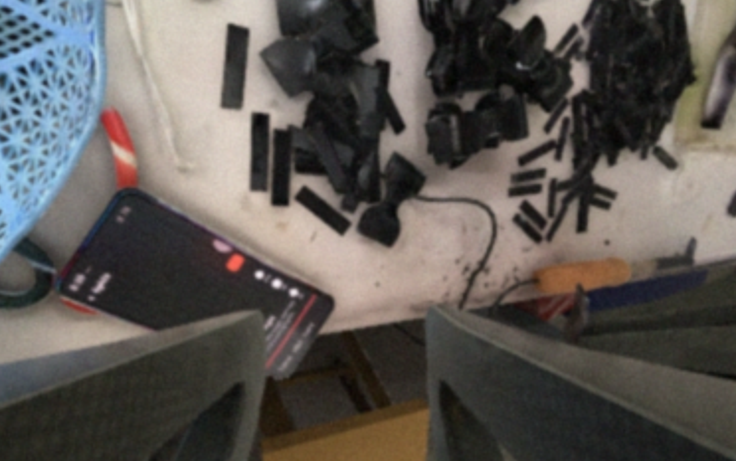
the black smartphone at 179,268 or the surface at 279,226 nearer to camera The black smartphone at 179,268 is the nearer one.
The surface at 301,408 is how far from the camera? Close to 1101 mm.
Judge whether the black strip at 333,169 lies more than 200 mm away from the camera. Yes.
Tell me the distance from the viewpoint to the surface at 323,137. Roughly 247 mm from the viewpoint.
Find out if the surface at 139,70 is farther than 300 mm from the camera No.
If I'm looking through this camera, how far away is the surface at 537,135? 337 mm or so.
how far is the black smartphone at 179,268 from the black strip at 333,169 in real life I get 115 mm.
